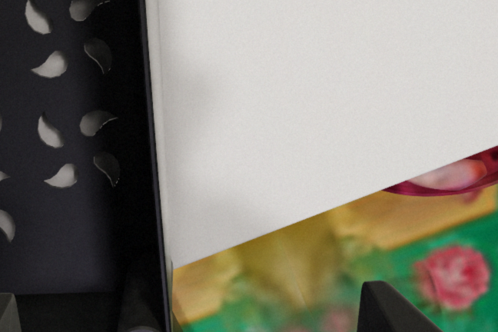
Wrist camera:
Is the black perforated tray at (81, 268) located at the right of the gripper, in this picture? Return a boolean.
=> False
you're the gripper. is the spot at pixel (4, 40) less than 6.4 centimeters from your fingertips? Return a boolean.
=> False
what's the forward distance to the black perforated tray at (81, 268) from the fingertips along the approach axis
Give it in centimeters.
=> 12.7
